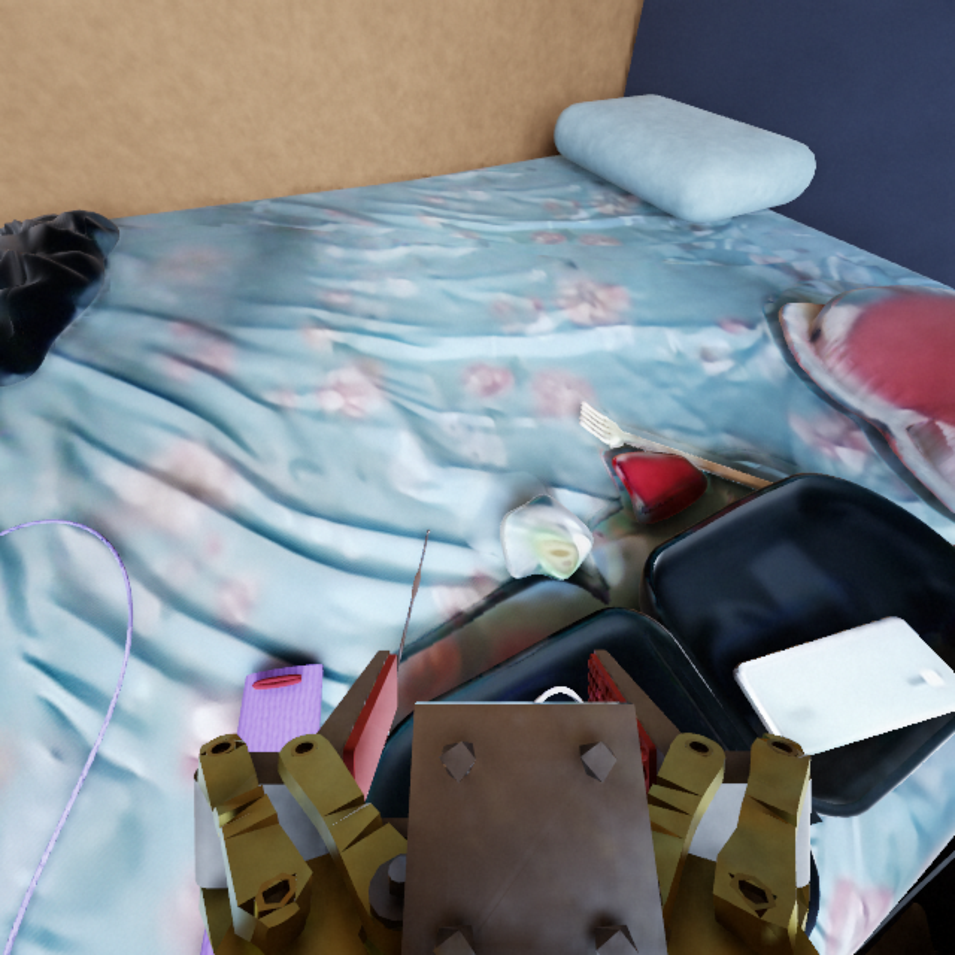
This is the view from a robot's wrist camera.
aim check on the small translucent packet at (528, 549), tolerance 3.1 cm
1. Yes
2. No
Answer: 2.
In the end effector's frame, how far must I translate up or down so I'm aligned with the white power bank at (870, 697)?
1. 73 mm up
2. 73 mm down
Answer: 2.
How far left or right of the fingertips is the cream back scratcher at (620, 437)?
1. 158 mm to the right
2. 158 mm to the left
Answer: 1.
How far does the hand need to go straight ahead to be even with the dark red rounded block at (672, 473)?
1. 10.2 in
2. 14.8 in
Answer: 1.
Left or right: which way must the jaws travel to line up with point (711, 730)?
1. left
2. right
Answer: 2.
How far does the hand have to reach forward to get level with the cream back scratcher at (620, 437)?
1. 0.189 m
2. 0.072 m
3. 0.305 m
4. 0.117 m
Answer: 3.
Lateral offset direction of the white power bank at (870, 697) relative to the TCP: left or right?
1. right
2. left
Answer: 1.
